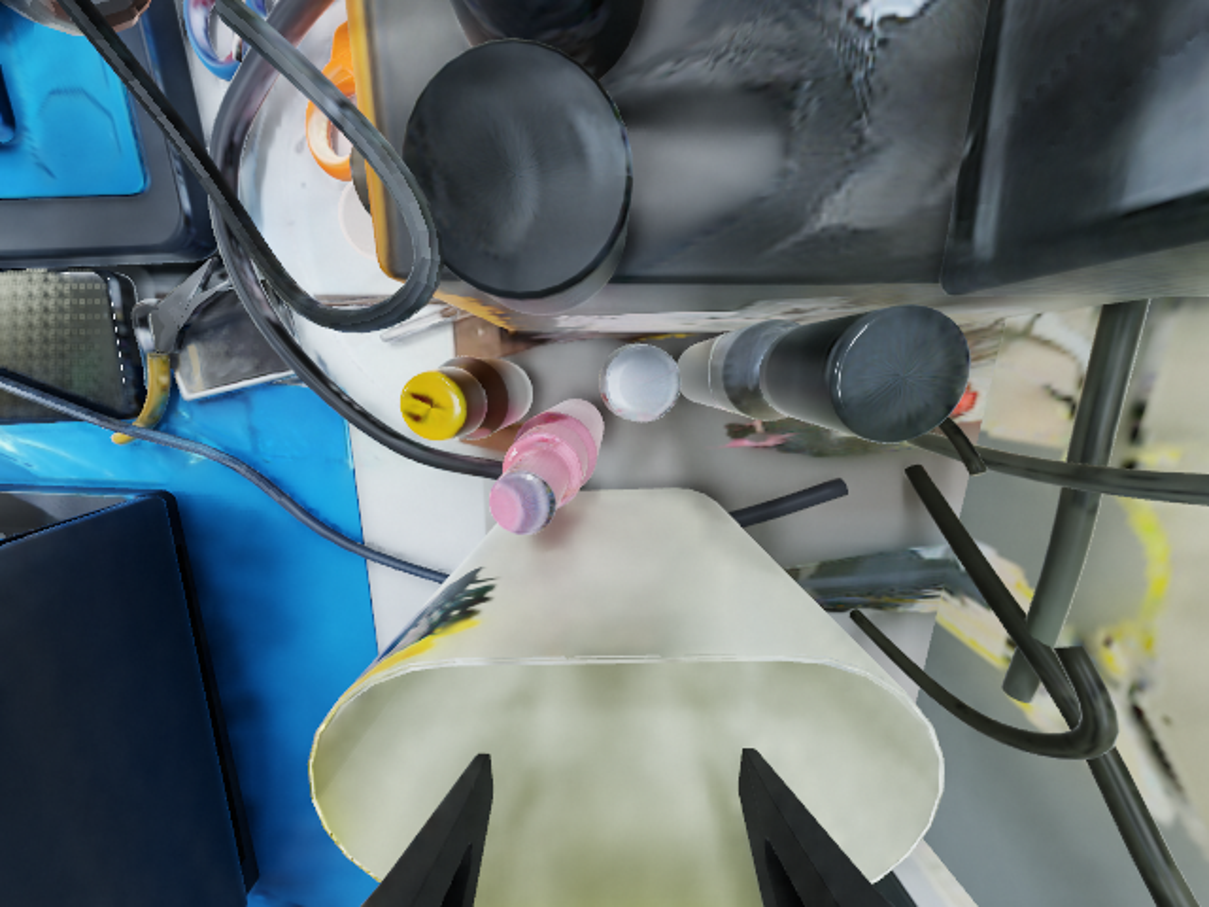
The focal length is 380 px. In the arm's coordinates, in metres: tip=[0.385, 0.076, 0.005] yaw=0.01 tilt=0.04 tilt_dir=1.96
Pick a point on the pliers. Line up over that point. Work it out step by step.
Pliers: at (193, 295)
Spot straight below the gripper: (612, 574)
Offset right in the picture ≈ -0.226 m
Offset up in the picture ≈ 0.136 m
Picture right, in the arm's axes = (cos(yaw), sin(yaw)) = (cos(0.01), sin(0.01)) = (1.000, 0.010)
Picture up, in the arm's axes = (-sin(yaw), cos(yaw)) = (-0.010, 1.000)
Move = offset right × picture right + offset up × picture up = -0.226 × (1.000, 0.010) + 0.136 × (-0.010, 1.000) = (-0.227, 0.134) m
Goal = tip + move = (0.385, 0.076) + (-0.227, 0.134) = (0.158, 0.210) m
Distance to move = √((-0.227)² + 0.134²) = 0.264 m
Lined up before moving (within 0.02 m)? 0.264 ≥ 0.02, so no
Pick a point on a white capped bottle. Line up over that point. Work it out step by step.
White capped bottle: at (648, 373)
Spot straight below the gripper: (612, 574)
Offset right in the picture ≈ 0.013 m
Offset up in the picture ≈ 0.096 m
Picture right, in the arm's axes = (cos(yaw), sin(yaw)) = (cos(0.01), sin(0.01)) = (1.000, 0.010)
Picture up, in the arm's axes = (-sin(yaw), cos(yaw)) = (-0.010, 1.000)
Move = offset right × picture right + offset up × picture up = 0.013 × (1.000, 0.010) + 0.096 × (-0.010, 1.000) = (0.012, 0.096) m
Goal = tip + move = (0.385, 0.076) + (0.012, 0.096) = (0.397, 0.172) m
Distance to move = √(0.012² + 0.096²) = 0.097 m
Lined up before moving (within 0.02 m)? 0.097 ≥ 0.02, so no
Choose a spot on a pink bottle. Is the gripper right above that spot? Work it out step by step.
Pink bottle: at (578, 427)
Spot straight below the gripper: (612, 574)
Offset right in the picture ≈ -0.013 m
Offset up in the picture ≈ 0.076 m
Picture right, in the arm's axes = (cos(yaw), sin(yaw)) = (cos(0.01), sin(0.01)) = (1.000, 0.010)
Picture up, in the arm's axes = (-sin(yaw), cos(yaw)) = (-0.010, 1.000)
Move = offset right × picture right + offset up × picture up = -0.013 × (1.000, 0.010) + 0.076 × (-0.010, 1.000) = (-0.014, 0.076) m
Goal = tip + move = (0.385, 0.076) + (-0.014, 0.076) = (0.371, 0.152) m
Distance to move = √((-0.014)² + 0.076²) = 0.077 m
Lined up (within 0.02 m)? 0.077 ≥ 0.02, so no
